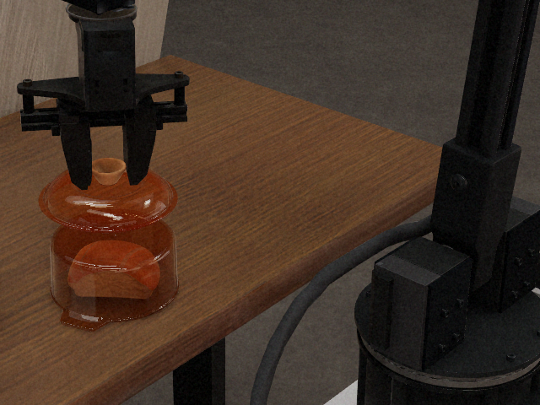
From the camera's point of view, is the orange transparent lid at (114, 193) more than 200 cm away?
No.
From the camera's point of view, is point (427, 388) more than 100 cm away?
No.
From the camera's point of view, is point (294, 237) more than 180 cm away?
No.
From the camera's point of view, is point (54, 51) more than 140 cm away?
No.
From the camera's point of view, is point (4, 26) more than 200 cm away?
No.
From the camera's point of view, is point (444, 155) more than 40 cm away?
Yes.
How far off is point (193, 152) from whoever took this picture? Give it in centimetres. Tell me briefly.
Depth: 95 cm.
